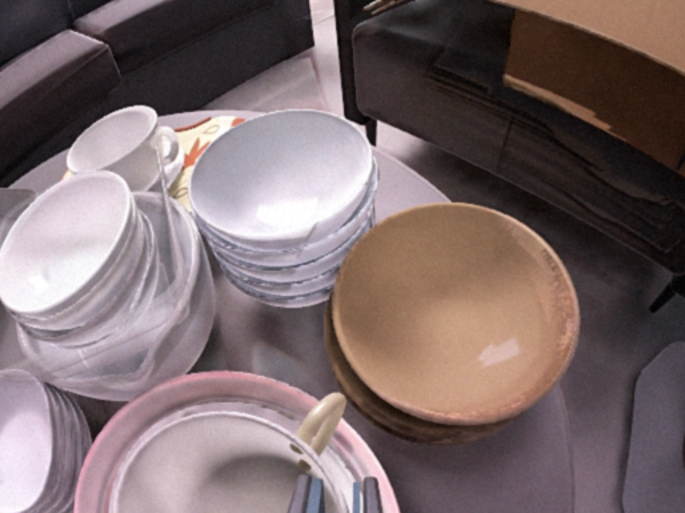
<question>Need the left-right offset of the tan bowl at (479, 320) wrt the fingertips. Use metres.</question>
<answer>right: 0.077 metres</answer>
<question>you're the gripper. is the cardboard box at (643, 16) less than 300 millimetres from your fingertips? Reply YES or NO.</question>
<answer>NO</answer>
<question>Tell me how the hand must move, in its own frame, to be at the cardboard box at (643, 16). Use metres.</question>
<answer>right: 0.271 metres, then up: 0.265 metres, then forward: 0.192 metres</answer>
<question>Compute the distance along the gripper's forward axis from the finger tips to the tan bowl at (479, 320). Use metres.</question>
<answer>approximately 0.130 metres</answer>
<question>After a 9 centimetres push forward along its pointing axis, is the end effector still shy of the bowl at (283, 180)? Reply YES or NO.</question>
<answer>YES</answer>
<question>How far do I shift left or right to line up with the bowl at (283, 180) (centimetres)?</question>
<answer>left: 4.8 centimetres</answer>
